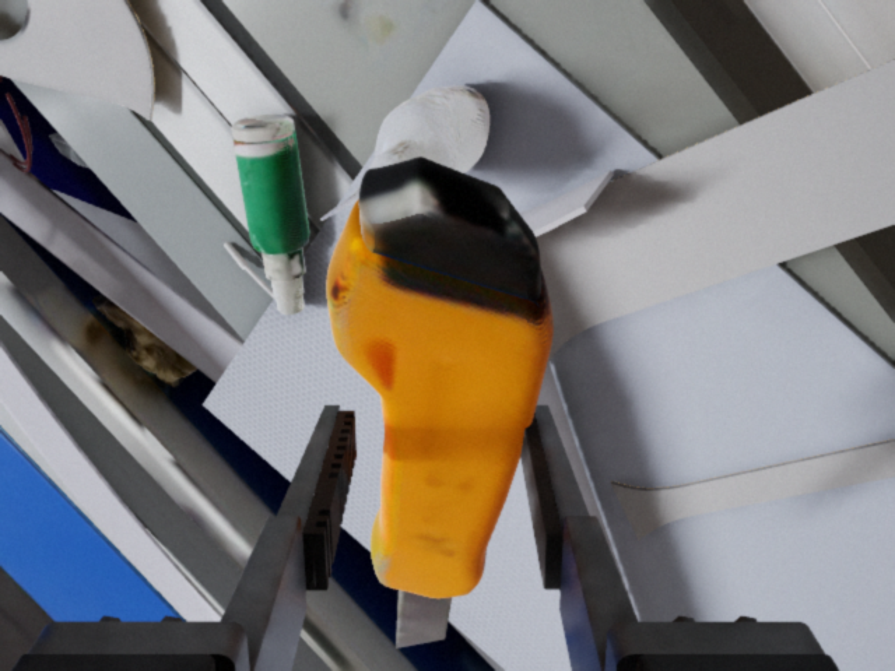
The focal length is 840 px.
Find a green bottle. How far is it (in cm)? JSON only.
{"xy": [280, 196], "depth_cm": 40.8}
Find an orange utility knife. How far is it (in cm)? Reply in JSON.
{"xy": [462, 466], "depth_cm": 19.9}
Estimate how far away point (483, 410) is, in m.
0.183
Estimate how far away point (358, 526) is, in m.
0.523
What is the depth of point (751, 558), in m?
0.425
